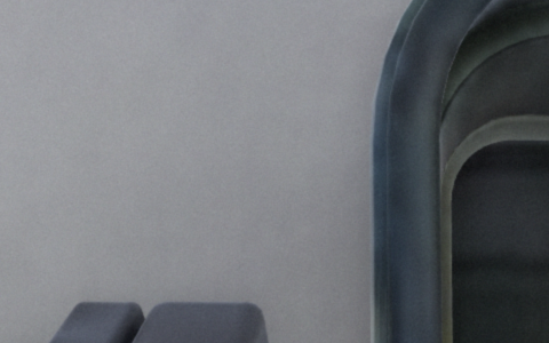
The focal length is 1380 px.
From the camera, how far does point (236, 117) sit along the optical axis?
18.0 centimetres

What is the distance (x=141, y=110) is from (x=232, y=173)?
14 mm

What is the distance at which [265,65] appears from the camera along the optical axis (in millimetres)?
181

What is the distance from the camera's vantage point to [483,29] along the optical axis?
142mm

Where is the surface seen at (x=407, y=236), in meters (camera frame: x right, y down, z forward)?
(0.011, 0.005, 0.116)

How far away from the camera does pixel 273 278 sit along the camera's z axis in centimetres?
17.8

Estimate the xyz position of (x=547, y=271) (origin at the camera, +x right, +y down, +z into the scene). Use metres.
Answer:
(0.036, 0.013, 0.179)

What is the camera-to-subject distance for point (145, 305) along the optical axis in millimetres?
176

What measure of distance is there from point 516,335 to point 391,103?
68 millimetres

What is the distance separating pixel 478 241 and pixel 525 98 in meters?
0.03

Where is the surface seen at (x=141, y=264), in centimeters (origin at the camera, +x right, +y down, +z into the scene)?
(-1.7, 1.2, 17.7)

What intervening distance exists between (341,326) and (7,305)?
4.2 cm

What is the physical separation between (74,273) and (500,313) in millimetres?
55

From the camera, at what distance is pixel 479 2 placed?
120 millimetres

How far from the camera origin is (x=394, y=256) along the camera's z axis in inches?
4.57

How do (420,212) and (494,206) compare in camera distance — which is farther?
(494,206)

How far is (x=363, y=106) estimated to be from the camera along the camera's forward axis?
18.2 cm

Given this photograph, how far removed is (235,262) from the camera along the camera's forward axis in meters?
0.18
